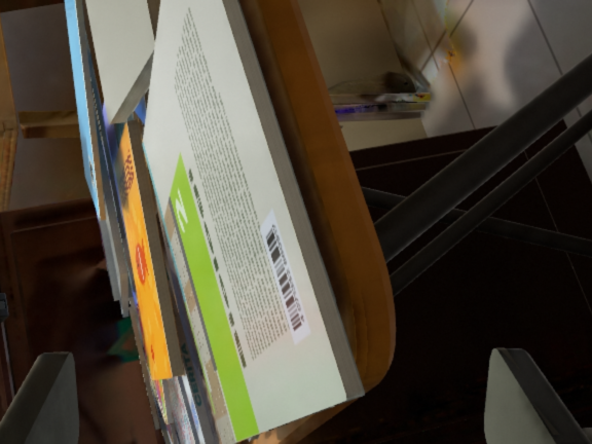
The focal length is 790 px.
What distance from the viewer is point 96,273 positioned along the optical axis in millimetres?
1007

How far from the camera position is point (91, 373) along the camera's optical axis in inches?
37.76

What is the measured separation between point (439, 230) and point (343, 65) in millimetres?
718

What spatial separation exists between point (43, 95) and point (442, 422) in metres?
1.031

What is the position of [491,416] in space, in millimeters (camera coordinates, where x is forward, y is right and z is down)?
(163, 40, 40)

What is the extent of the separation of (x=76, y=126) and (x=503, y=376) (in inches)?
40.38

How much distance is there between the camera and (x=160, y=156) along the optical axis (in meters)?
0.392

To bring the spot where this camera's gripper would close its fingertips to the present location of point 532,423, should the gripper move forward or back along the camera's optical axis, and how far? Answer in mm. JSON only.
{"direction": "back", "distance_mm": 38}

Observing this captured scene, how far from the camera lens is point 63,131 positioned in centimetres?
110.8

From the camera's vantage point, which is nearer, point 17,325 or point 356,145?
point 17,325

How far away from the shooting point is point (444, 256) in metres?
1.113

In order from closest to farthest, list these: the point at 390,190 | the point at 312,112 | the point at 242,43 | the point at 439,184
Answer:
the point at 242,43, the point at 312,112, the point at 439,184, the point at 390,190

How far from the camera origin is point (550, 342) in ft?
3.590

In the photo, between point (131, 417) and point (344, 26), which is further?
point (344, 26)

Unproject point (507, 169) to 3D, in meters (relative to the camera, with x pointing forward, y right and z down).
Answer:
(1.188, 0.315, -0.079)

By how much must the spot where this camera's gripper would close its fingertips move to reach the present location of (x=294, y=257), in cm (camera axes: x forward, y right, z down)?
(4.2, 0.3, -2.2)

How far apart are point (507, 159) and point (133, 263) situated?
0.283 meters

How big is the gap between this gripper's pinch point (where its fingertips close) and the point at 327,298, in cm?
3.8

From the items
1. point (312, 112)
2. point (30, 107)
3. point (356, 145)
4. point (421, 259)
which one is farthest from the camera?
point (356, 145)

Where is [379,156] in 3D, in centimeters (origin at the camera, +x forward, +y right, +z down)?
(116.3, 12.3, -9.6)

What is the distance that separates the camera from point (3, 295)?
0.847 metres

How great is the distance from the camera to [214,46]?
0.826ft

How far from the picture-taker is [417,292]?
1.085 m

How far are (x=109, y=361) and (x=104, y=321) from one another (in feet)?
0.170

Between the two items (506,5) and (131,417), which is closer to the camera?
(131,417)

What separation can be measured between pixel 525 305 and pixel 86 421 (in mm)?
609

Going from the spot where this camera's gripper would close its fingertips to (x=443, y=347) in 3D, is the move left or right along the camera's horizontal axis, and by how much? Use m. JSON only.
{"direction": "right", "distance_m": 0.201}
